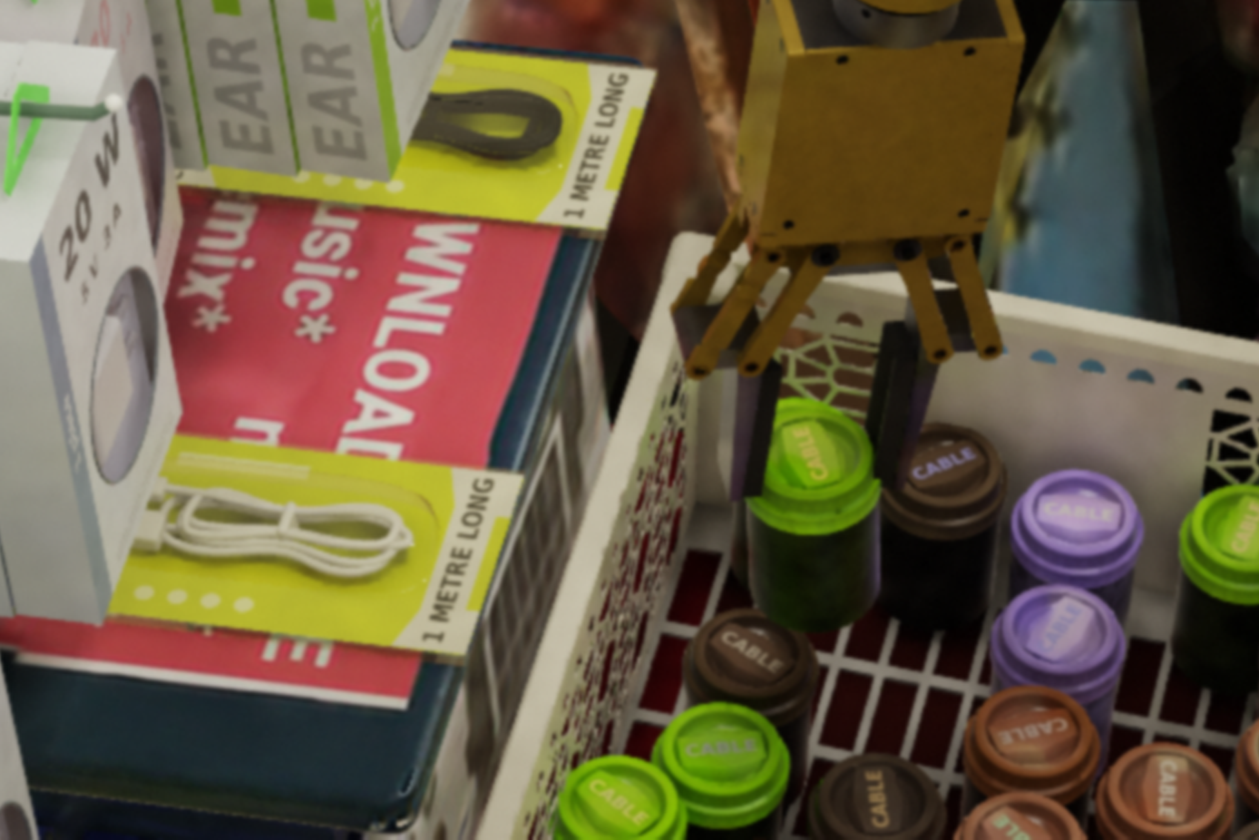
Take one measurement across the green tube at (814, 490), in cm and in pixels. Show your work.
Physical size ≈ 8.4 cm
Edge pixels: (811, 632), (816, 408)
Apparent size = sqrt((816 - 811)^2 + (632 - 408)^2) = 224 px
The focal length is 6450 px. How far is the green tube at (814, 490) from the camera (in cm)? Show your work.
Distance = focal length * physical size / apparent size = 6450 * 8.4 / 224 = 241.9 cm
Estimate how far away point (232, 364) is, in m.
2.32
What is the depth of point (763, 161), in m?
2.19
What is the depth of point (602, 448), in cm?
255.9
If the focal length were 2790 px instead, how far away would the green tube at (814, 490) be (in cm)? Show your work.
Distance = focal length * physical size / apparent size = 2790 * 8.4 / 224 = 104.6 cm
